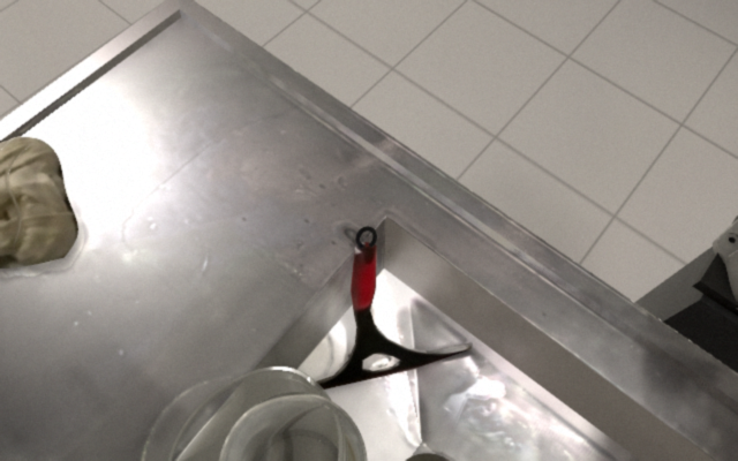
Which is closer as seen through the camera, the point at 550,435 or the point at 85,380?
the point at 85,380

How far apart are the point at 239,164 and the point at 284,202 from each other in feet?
0.281

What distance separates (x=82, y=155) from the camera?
763 mm

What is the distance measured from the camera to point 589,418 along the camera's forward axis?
0.769 meters

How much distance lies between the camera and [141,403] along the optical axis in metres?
0.627

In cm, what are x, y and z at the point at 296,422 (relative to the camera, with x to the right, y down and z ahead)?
(-8.8, 23.5, 69.1)

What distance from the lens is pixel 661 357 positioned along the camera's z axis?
640 mm

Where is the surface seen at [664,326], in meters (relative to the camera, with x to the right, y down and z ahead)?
(0.338, 0.110, 0.645)

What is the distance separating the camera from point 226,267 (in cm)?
69.3

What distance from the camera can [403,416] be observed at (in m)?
0.812

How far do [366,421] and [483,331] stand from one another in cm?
21.1

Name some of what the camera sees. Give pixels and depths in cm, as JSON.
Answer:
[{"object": "black squeegee", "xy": [367, 273], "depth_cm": 71.2}]

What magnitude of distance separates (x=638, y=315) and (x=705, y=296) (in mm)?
93

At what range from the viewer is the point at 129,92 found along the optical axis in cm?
80.6

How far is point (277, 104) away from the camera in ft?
2.605

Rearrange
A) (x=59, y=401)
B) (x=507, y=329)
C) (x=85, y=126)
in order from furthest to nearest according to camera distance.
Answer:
(x=85, y=126) > (x=507, y=329) > (x=59, y=401)

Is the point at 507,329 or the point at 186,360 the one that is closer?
the point at 186,360

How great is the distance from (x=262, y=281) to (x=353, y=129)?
23.9 centimetres
